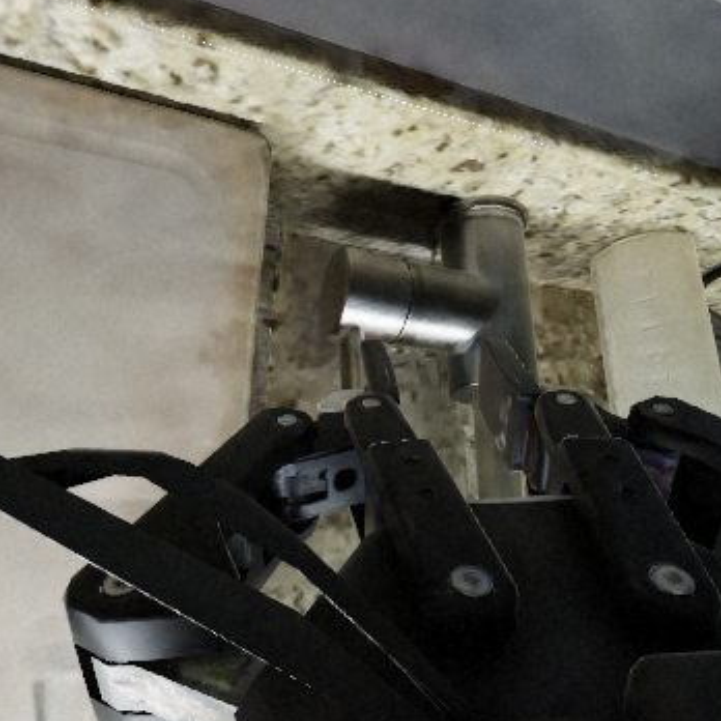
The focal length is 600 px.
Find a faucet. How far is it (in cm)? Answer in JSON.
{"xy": [363, 297], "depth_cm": 28.2}
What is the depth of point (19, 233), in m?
0.23
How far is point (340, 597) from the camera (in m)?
0.06
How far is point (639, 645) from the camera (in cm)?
7.3
